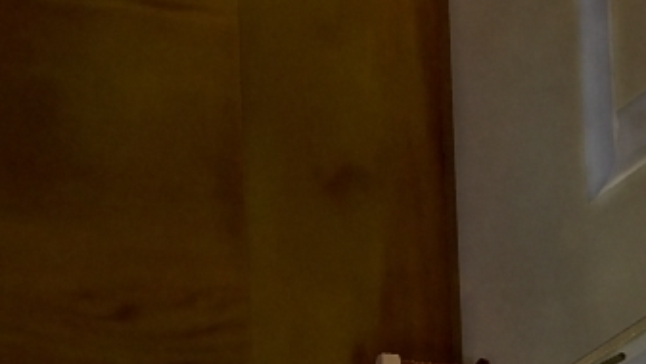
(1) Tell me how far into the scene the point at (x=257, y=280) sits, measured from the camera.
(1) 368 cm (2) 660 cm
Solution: 1
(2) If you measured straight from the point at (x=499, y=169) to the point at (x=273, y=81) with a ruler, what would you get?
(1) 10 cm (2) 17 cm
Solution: 2
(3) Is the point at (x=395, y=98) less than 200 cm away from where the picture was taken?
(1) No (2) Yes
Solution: 1
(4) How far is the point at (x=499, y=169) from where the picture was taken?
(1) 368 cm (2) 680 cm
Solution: 1
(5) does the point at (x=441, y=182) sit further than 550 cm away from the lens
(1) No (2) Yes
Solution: 1
